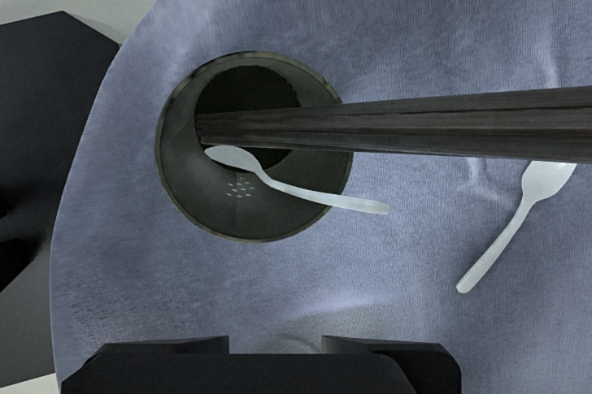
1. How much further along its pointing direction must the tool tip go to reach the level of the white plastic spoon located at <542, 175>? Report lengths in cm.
~14.5 cm
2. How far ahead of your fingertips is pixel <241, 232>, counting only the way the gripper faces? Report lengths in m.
~0.026 m
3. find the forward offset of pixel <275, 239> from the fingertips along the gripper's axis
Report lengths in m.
~0.023 m
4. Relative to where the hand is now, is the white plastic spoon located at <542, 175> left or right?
Right
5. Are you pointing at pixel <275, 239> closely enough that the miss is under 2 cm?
No
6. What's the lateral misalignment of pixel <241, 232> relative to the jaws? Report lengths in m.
0.016 m left
